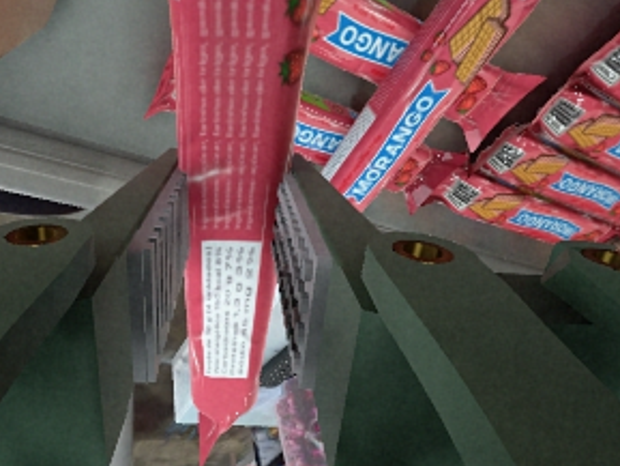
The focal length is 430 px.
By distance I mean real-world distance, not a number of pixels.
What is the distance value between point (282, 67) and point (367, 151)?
22.2 centimetres

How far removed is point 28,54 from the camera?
232 millimetres

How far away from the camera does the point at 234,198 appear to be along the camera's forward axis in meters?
0.097

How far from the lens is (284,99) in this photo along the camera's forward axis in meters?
0.083

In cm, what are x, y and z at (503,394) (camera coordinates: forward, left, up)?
(2.8, -1.0, -0.9)

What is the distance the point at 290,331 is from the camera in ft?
0.235

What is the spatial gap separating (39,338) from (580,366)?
0.038 meters

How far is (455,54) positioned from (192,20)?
22.3cm

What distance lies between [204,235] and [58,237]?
6.3 cm

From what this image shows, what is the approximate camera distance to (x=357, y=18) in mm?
256

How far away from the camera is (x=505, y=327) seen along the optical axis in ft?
0.115

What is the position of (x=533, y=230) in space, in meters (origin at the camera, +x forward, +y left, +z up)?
(0.462, -0.199, 0.001)

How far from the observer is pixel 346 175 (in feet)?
1.002

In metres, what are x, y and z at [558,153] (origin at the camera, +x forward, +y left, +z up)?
(0.393, -0.186, 0.062)

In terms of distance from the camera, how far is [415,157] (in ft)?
1.146

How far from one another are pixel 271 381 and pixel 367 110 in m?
0.483

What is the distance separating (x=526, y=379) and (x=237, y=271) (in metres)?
0.090

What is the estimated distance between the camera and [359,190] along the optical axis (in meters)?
0.316
